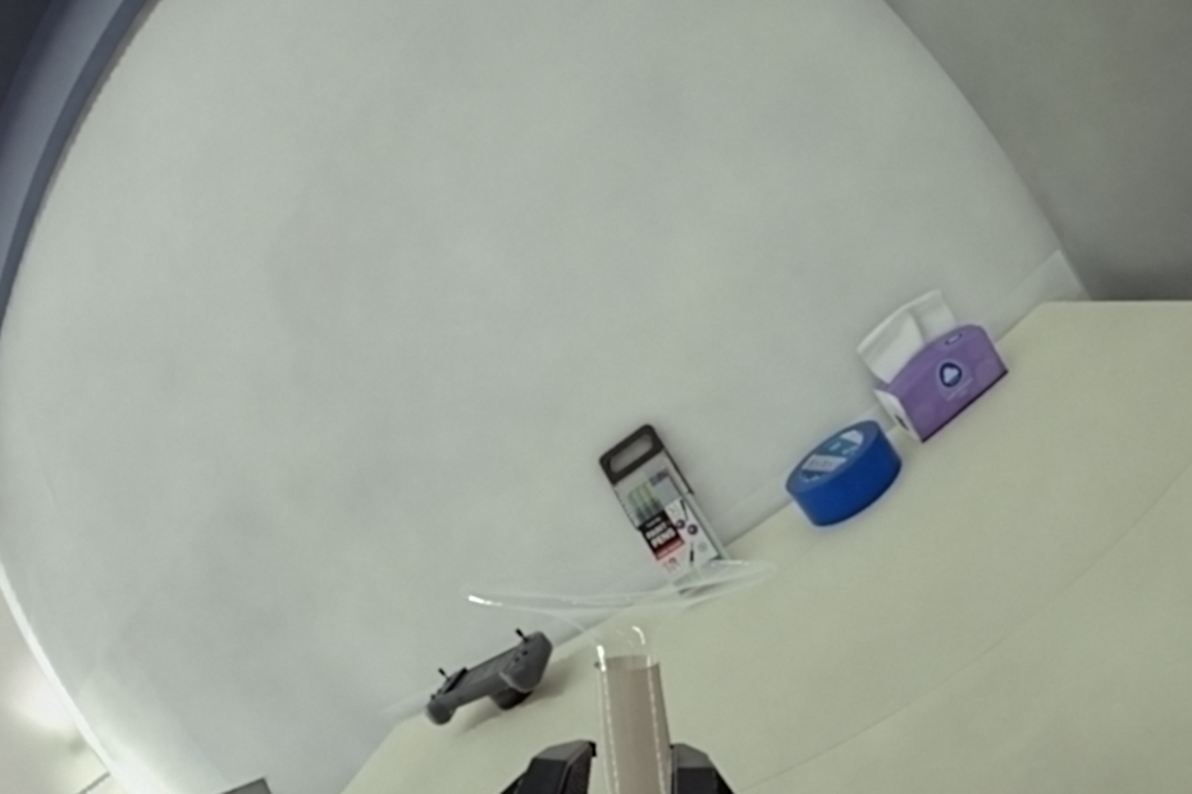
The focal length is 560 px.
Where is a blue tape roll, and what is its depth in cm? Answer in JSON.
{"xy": [853, 466], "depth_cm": 49.7}
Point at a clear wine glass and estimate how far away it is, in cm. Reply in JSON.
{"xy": [640, 718], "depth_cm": 10.0}
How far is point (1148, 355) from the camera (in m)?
0.335
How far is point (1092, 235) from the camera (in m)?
0.522
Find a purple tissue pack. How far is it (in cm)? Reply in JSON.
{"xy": [927, 377], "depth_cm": 53.4}
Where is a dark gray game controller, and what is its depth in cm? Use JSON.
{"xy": [468, 686], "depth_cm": 55.3}
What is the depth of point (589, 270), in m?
0.658
